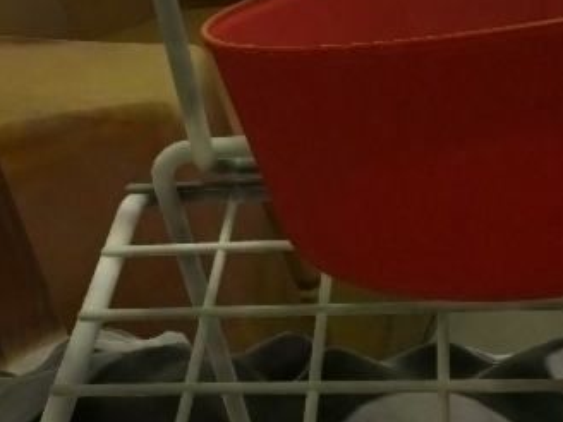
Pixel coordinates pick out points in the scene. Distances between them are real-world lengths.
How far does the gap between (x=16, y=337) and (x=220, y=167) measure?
36.3 cm

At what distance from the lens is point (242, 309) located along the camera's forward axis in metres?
0.31

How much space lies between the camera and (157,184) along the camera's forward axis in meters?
0.35

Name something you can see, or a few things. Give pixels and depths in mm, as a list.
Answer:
- white wire shelf rack (74,371): 300 mm

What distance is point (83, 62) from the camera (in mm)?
1281

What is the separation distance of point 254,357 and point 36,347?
151 mm

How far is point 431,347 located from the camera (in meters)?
0.62

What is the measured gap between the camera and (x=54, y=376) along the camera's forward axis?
566mm

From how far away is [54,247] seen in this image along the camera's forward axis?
1.34 m

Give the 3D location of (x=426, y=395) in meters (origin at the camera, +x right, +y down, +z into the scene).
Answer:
(0.057, 0.072, 0.538)

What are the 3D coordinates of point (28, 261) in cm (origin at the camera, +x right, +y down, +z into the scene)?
(-13.4, 2.7, 71.1)

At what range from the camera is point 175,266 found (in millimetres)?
1298

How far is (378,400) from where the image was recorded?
54.1cm
